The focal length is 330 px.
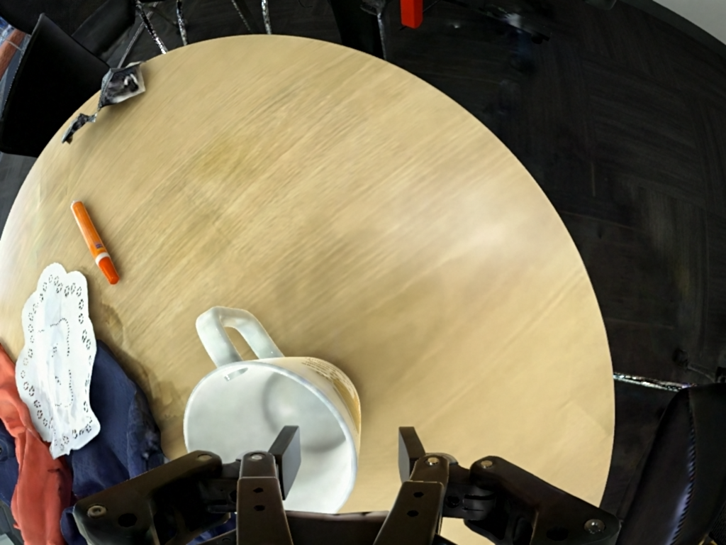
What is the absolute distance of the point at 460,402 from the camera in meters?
0.213

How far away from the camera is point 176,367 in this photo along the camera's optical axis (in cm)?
24.3

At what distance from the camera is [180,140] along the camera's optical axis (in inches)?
10.48

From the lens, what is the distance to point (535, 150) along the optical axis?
3.045 feet

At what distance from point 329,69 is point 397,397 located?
0.897ft

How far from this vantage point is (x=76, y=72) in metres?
0.445

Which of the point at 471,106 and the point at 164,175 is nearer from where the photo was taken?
the point at 164,175

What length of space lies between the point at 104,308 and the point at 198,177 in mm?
167

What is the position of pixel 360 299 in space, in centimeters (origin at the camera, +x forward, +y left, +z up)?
(22.9, 0.2, -1.9)

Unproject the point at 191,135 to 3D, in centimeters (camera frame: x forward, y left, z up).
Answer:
(26.5, 16.2, 13.0)

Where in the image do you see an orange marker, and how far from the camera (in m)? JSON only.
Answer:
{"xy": [82, 213], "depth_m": 0.264}

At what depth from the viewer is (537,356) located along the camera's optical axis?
20.8cm

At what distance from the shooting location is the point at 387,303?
0.742 feet

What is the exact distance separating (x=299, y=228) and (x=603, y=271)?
1032 millimetres

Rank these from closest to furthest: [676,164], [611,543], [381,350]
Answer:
[611,543] < [381,350] < [676,164]

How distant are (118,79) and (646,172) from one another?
147.2 centimetres

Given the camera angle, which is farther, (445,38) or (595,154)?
(445,38)

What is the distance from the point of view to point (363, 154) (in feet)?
0.786

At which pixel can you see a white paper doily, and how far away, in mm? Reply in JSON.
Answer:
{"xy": [41, 366], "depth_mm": 254}
